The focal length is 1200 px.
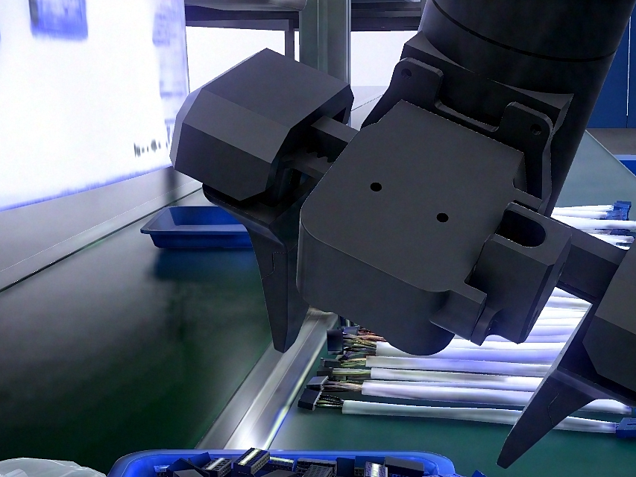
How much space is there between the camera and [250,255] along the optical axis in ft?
5.043

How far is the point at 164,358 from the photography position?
1.038 meters

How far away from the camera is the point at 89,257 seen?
1.535 meters

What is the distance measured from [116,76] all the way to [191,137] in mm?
198

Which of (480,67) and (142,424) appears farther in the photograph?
(142,424)

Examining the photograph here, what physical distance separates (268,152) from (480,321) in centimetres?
10.3

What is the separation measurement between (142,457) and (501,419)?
10.28 inches

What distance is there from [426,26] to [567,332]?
670 mm

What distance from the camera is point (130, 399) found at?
91.9 centimetres

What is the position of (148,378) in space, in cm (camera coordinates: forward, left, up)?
(97.4, 13.9, -11.5)

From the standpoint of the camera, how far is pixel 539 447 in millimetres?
770

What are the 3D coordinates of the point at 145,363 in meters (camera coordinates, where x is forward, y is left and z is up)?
(1.022, 0.147, -0.107)

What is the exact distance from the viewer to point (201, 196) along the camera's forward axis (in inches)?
84.16

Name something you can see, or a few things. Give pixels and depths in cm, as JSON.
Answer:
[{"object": "finished harness", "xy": [495, 395], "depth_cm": 84.8}, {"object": "sleeved wire assembly", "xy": [385, 347], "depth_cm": 90.8}, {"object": "connector housing", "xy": [215, 463], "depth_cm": 65.9}]

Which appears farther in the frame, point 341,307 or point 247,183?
point 247,183

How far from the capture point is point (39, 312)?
1220mm

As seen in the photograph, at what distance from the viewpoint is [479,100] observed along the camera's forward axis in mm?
336
